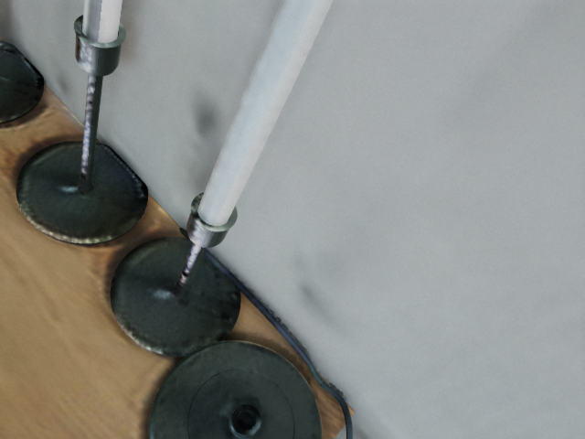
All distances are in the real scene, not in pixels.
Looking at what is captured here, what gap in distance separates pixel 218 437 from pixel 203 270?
0.154m

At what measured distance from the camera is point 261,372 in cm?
49.1

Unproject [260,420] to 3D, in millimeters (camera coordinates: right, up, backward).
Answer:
(-25, -160, -457)

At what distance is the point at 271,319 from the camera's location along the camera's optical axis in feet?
1.717

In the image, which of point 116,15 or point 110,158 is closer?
point 116,15

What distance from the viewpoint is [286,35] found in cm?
26.6

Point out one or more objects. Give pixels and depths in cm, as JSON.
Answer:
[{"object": "white candle", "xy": [281, 45], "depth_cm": 27.1}, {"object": "tall black candle holder", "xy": [58, 199], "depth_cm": 52.5}]

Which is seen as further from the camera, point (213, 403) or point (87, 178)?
point (87, 178)

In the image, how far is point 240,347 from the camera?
19.64 inches

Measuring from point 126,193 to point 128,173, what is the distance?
2.5 cm

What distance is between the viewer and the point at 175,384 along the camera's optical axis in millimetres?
463

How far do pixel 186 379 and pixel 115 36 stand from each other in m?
0.269

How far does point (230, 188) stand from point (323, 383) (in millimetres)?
241

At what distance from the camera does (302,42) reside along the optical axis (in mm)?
268

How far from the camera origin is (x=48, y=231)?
50.7 centimetres

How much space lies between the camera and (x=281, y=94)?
0.297 meters

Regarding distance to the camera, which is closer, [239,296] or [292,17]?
[292,17]

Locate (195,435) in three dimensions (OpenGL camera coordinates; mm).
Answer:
(-76, -168, -446)
